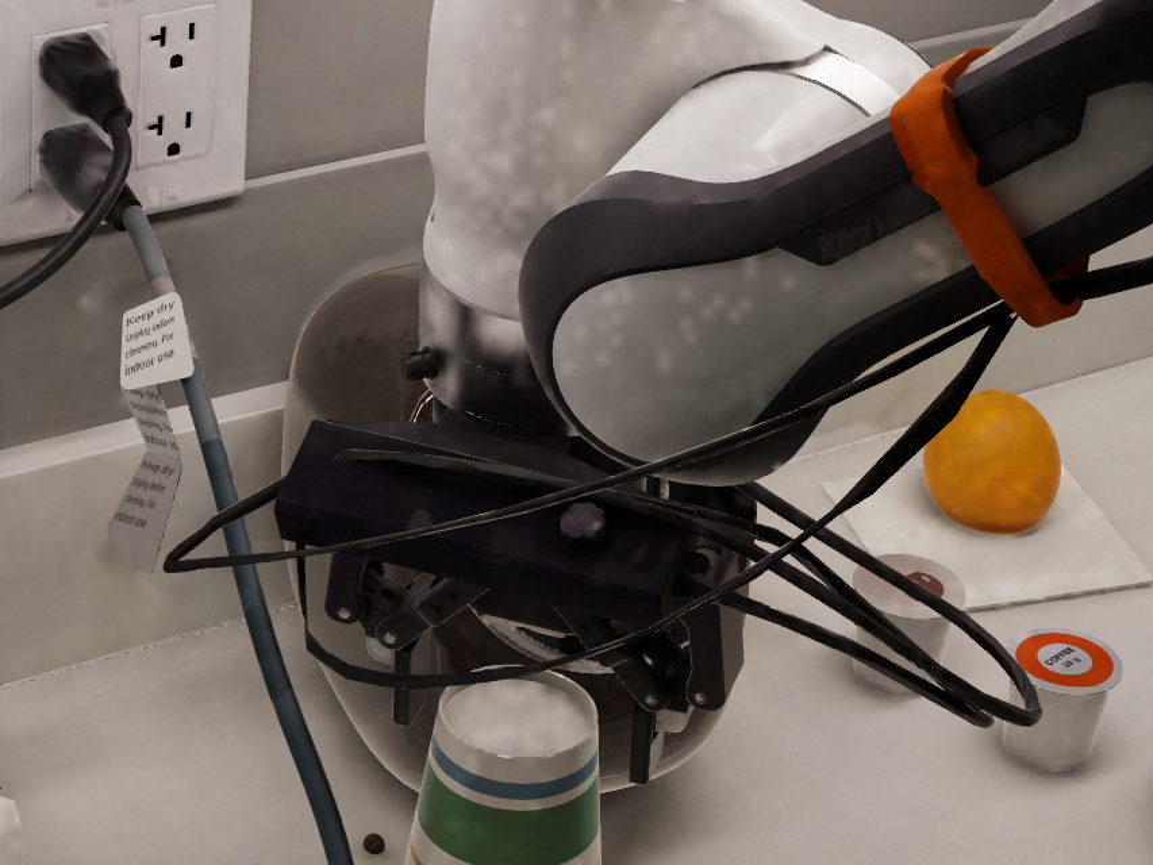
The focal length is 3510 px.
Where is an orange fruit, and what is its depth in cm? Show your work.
Location: (975, 484)
Edges: (951, 520), (1042, 415)
Size in pixels = √((1042 - 951)² + (520 - 415)²) = 139 px
Real size ≈ 6.5 cm
Depth = focal length × real size / size in pixels = 3510 × 6.5 / 139 = 164.1 cm
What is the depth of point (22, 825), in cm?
139.7
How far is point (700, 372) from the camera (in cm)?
101.6
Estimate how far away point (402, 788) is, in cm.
144.2
